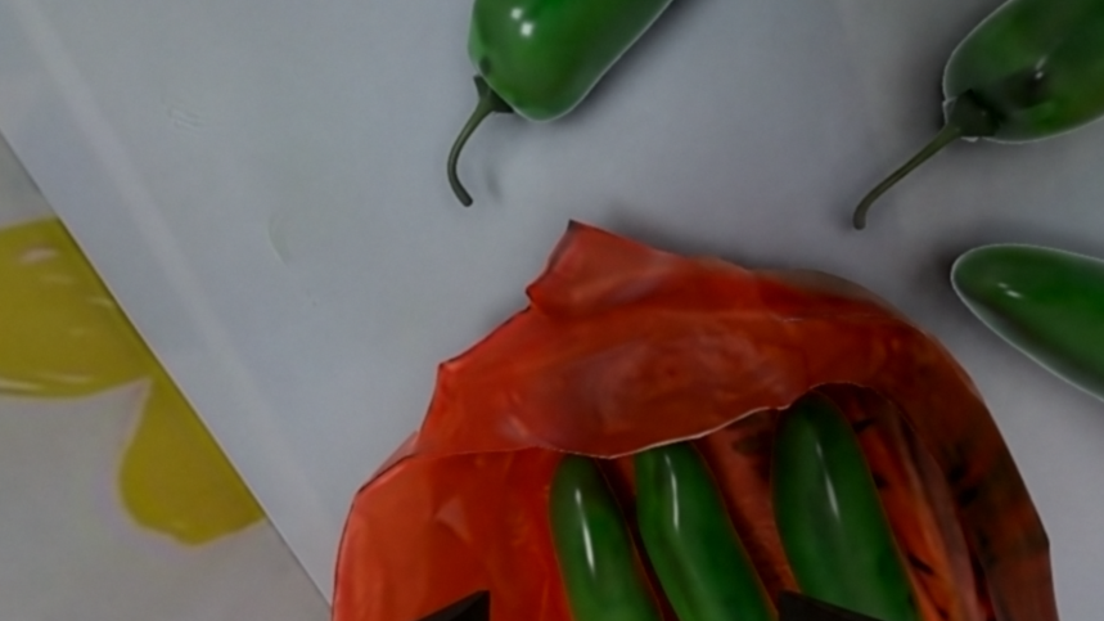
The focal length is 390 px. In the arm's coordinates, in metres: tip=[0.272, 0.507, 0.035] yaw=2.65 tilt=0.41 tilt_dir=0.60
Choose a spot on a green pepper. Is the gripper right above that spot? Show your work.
Green pepper: pixel (683, 563)
Spot straight below the gripper: (646, 474)
Error right in the image ≈ 0.014 m
Error up in the image ≈ -0.026 m
Image right, in the arm's axes = (cos(yaw), sin(yaw)) = (cos(2.65), sin(2.65)) = (-0.882, 0.472)
Image up, in the arm's axes = (-sin(yaw), cos(yaw)) = (-0.472, -0.882)
Move = error right * image right + error up * image up = 0.014 * (-0.882, 0.472) + (-0.026) * (-0.472, -0.882) = (0.000, 0.030) m
New position = tip + move = (0.272, 0.507) + (0.000, 0.030) = (0.272, 0.537) m
Distance to move = sqrt(0.000^2 + 0.030^2) = 0.030 m
Lined up (within 0.02 m)? 0.030 >= 0.02, so no
